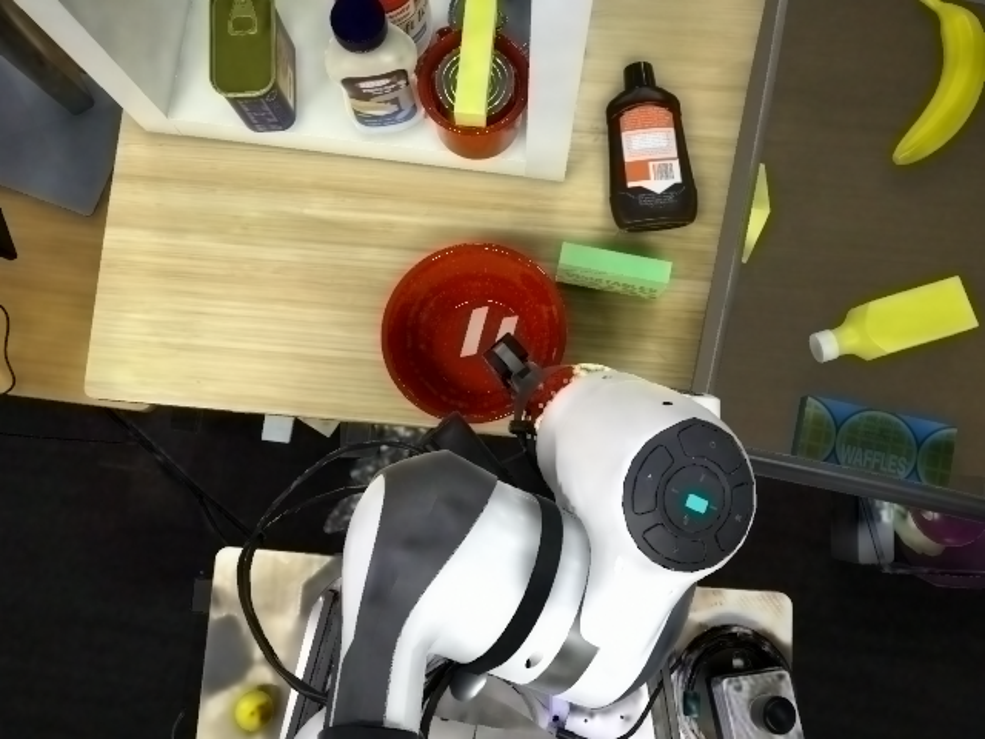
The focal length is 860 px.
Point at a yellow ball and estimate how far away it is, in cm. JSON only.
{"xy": [254, 708], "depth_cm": 95.6}
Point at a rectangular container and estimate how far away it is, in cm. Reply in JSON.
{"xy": [262, 70], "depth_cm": 72.1}
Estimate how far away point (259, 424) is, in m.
1.837
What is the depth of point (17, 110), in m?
1.164
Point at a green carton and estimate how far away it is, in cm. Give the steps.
Pixel: (597, 276)
Endpoints: (558, 261), (667, 281)
Size in pixels = √((667 − 558)² + (281 − 261)²) = 111 px
Actual size ≈ 9.5 cm
Distance from the camera = focal length × actual size / size in pixels = 860 × 9.5 / 111 = 73.6 cm
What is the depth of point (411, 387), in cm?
73.5
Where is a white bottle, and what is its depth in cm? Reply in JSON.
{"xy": [379, 76], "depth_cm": 68.1}
